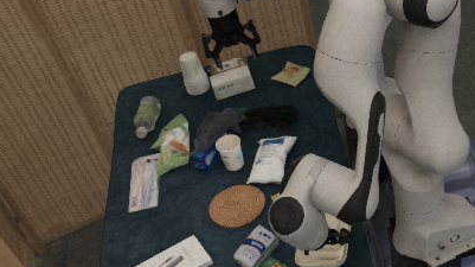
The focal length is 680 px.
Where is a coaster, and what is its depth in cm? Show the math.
Location: (246, 203)
Edge pixels: (209, 215), (264, 197)
Span in pixels = √((264 − 209)² + (215 − 197)²) = 58 px
True span ≈ 15.5 cm
Depth = focal length × true span / span in pixels = 680 × 15.5 / 58 = 181.7 cm
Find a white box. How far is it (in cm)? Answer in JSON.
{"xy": [188, 264], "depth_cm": 171.3}
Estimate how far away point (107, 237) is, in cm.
186.9
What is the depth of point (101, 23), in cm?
252.8
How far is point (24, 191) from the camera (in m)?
2.785
